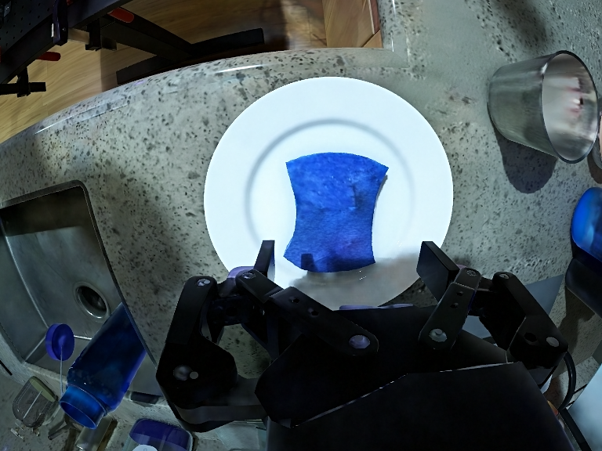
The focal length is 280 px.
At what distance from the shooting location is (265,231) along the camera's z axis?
25.7cm

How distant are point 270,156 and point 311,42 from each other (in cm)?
94.3

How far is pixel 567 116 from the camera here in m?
0.172

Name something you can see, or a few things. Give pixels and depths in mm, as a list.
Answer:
- clear container [35, 390]: 377 mm
- small steel cup [549, 118]: 197 mm
- blue water bottle [103, 361]: 300 mm
- blue sponge [343, 196]: 225 mm

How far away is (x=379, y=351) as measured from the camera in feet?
0.255

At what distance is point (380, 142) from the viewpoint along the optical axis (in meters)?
0.227

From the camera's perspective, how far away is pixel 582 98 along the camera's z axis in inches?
5.75

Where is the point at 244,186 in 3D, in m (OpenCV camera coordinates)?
(-0.048, -0.033, 0.235)

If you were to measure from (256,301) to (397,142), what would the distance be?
181mm

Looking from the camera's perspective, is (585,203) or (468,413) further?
(585,203)

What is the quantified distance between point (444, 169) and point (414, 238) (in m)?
0.071

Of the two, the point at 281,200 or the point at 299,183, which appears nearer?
the point at 299,183

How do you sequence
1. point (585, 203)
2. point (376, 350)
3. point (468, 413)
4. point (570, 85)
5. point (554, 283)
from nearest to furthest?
point (468, 413), point (376, 350), point (570, 85), point (585, 203), point (554, 283)

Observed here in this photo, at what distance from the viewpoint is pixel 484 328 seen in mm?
314

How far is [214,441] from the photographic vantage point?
426 millimetres

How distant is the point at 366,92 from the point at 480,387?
211mm

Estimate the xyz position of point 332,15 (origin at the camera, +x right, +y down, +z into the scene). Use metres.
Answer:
(0.086, -0.571, 0.614)

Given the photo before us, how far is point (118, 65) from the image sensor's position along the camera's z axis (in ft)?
3.009
